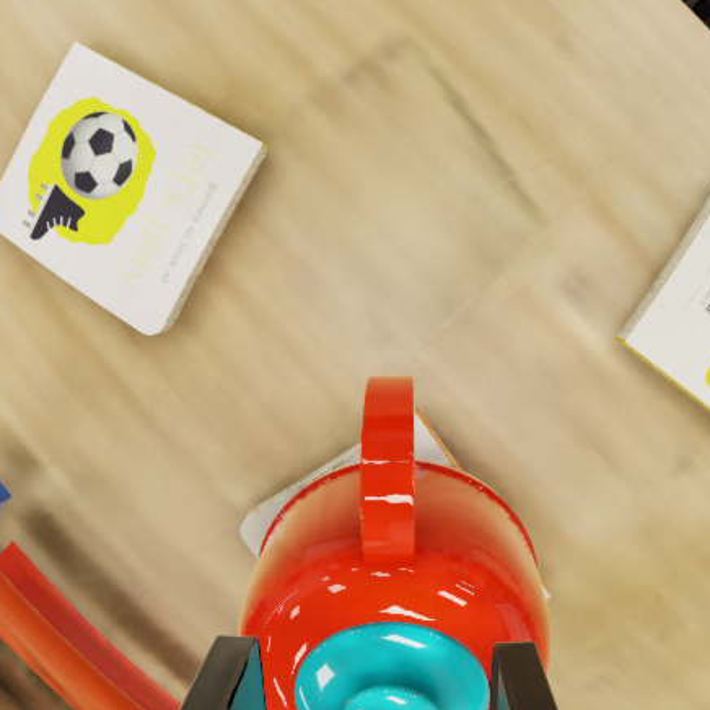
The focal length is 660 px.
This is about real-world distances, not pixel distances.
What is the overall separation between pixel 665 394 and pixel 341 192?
159 millimetres

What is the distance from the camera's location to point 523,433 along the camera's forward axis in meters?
0.262

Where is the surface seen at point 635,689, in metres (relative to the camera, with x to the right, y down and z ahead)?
(0.131, 0.171, 0.276)

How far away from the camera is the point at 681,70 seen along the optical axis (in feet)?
0.771

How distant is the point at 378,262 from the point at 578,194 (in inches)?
3.38

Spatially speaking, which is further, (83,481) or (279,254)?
(83,481)

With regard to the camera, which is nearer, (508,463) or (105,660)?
(508,463)

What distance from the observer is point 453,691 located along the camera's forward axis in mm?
172

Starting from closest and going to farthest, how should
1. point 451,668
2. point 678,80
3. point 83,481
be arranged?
point 451,668 < point 678,80 < point 83,481

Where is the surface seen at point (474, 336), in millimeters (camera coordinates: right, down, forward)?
(47, -7, 258)

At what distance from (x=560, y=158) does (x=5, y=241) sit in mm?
249

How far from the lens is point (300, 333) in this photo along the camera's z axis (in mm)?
264

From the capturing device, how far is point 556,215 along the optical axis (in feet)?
0.816

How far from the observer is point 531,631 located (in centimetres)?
18.0

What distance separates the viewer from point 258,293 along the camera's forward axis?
0.864ft

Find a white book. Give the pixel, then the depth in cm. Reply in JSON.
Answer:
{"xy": [113, 170], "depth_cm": 24.8}

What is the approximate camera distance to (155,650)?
0.293 meters

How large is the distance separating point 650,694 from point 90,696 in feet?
0.824

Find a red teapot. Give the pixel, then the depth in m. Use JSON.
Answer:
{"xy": [342, 572], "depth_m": 0.180}
